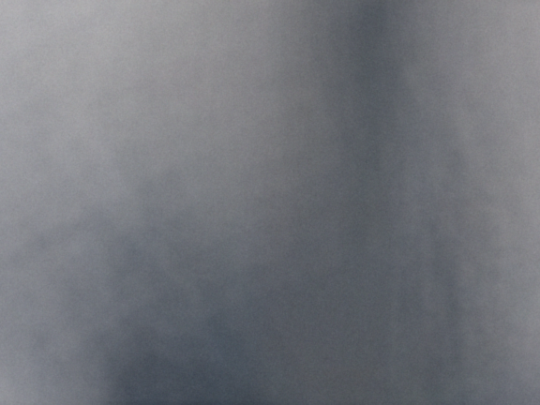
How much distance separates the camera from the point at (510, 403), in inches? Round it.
about 4in
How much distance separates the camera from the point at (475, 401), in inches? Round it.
about 4in
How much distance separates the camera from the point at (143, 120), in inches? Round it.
about 3in
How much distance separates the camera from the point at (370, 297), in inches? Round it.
about 4in
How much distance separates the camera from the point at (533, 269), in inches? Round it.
about 4in
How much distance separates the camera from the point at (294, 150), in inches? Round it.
about 3in
